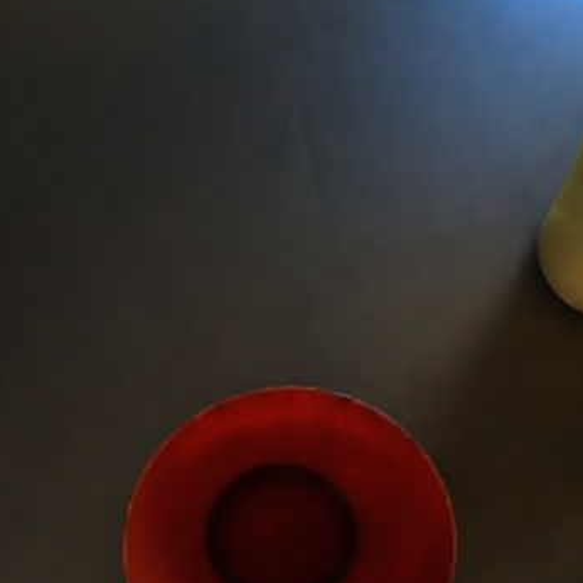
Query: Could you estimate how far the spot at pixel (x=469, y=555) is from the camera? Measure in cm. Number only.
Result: 20.4
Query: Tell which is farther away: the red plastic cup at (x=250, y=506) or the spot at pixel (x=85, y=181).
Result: spot at pixel (x=85, y=181)
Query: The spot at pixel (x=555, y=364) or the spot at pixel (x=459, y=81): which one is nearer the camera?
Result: spot at pixel (x=555, y=364)
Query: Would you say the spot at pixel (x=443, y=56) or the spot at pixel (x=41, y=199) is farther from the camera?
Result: spot at pixel (x=443, y=56)
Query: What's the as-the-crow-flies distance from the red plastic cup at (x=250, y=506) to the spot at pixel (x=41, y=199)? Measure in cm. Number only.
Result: 16.5
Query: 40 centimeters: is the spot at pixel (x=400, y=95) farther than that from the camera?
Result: no
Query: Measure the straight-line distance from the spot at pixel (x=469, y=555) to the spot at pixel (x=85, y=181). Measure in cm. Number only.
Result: 23.0
